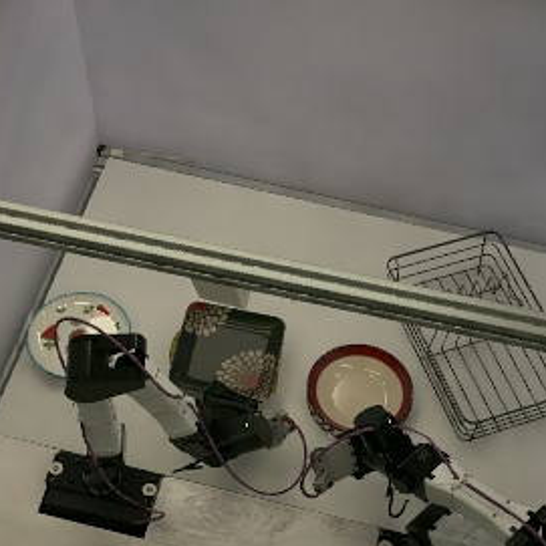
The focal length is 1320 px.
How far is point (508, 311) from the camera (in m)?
1.347
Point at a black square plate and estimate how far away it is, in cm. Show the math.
Location: (246, 339)
Endpoints: (177, 342), (277, 362)
Size in pixels = sqrt((277 - 177)**2 + (362 - 342)**2) = 102 px
Real size ~ 19.3 cm
Distance = focal length * real size / size in pixels = 1320 * 19.3 / 102 = 249.8 cm
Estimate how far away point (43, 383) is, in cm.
252.0
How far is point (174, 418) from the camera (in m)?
2.164
